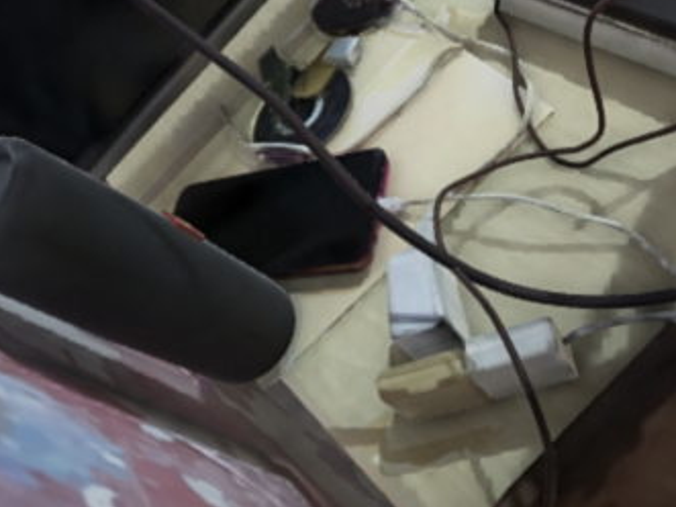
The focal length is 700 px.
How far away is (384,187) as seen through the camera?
0.424 meters

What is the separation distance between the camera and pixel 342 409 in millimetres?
369

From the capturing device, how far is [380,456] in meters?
0.343

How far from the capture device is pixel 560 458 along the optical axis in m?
0.260

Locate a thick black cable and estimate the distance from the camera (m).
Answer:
(532, 293), 0.296 m

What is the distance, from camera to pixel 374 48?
0.503m

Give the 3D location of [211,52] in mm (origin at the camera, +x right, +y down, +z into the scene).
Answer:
(-49, -81, 309)

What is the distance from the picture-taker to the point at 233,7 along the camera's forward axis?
1.655 ft

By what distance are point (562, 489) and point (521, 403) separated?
0.067 m

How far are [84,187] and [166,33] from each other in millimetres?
210

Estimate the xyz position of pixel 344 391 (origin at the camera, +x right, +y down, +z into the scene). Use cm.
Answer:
(0.5, 7.6, 37.5)

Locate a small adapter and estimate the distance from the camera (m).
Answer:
[495, 373], 0.300 m

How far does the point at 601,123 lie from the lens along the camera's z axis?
0.332 metres

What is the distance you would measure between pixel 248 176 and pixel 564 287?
237mm

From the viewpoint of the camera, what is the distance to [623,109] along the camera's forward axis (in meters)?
0.370

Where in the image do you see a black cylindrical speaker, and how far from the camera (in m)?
[54, 242], 0.299 m
